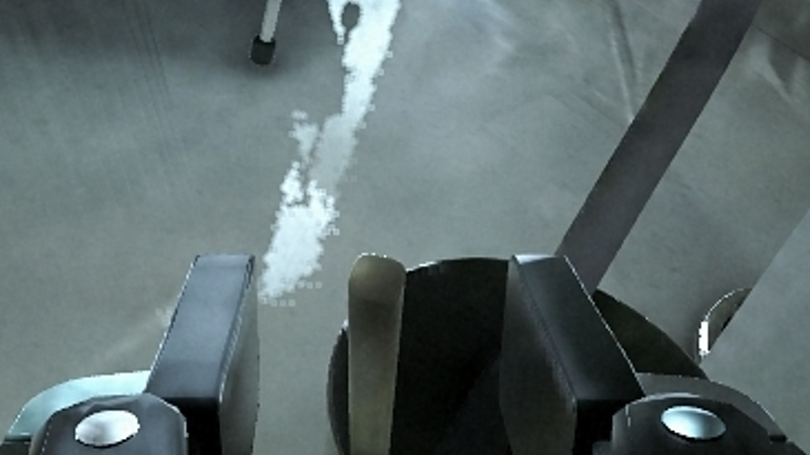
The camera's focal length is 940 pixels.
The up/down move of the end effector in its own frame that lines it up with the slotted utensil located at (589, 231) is 1.2 centimeters down.
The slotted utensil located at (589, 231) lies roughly 8.2 centimeters from the fingertips.
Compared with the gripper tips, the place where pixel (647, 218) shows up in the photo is higher.
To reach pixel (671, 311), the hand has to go right.
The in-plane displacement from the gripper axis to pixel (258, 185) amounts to 4.2 centimeters to the left and 7.8 centimeters down.
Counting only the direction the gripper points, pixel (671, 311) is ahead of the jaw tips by 29.6 centimeters.
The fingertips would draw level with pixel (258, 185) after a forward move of 31.0 centimeters.
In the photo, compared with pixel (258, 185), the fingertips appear lower.
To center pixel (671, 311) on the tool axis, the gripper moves 15.3 centimeters to the right and 13.7 centimeters down.
